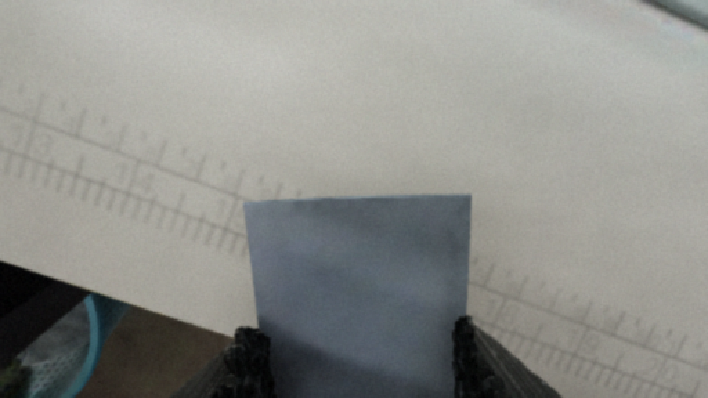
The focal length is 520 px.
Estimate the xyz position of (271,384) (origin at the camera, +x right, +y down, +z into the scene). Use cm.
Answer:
(-1.5, 3.5, 9.7)

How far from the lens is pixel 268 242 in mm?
86

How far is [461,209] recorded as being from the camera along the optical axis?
0.08m

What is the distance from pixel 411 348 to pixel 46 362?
843 mm

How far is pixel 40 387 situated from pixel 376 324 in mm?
785

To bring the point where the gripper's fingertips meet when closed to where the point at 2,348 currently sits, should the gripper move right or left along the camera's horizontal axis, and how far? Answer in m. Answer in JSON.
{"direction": "left", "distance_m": 0.197}

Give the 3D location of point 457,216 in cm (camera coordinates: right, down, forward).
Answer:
(1.7, 0.3, 8.4)

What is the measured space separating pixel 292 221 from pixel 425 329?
3.1 centimetres

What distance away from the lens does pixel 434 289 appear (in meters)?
0.09

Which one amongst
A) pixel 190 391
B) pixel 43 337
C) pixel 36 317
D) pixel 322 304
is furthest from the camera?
pixel 43 337

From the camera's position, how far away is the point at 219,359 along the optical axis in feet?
0.27

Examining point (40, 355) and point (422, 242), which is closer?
point (422, 242)

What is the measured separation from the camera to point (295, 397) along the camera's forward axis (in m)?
0.10

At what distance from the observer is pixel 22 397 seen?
691mm

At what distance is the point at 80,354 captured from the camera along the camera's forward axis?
30.34 inches

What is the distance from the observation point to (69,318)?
0.69 meters

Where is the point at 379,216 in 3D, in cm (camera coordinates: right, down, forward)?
(0.4, 0.3, 8.4)

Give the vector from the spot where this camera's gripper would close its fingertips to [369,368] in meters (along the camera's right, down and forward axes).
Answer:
(0.002, 0.003, -0.001)

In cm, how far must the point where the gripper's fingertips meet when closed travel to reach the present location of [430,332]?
1.4

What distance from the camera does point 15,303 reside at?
29.2cm

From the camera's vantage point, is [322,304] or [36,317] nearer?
[322,304]

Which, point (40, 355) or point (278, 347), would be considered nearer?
point (278, 347)

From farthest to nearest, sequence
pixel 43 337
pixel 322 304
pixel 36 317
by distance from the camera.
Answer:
pixel 43 337 > pixel 36 317 > pixel 322 304

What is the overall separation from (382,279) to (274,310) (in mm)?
20

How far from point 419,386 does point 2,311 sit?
27.2 centimetres

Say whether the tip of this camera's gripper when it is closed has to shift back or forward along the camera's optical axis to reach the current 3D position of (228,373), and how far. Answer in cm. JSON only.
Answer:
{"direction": "back", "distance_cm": 2.2}
